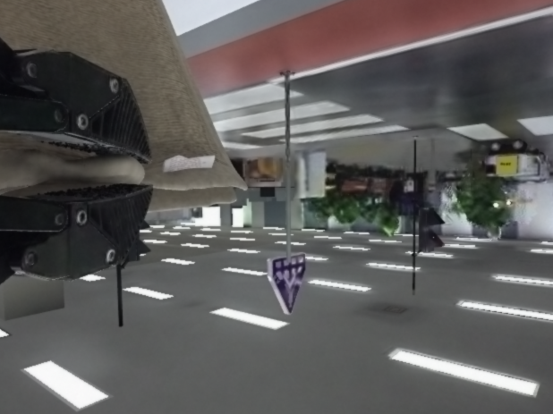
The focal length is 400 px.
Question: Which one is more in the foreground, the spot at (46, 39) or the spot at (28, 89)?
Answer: That would be the spot at (28, 89).

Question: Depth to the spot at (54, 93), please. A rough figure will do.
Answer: It's 11 cm away.

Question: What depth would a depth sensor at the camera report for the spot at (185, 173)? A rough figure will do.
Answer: Roughly 23 cm from the viewpoint.

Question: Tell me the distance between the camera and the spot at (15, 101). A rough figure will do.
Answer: Close to 10 cm.

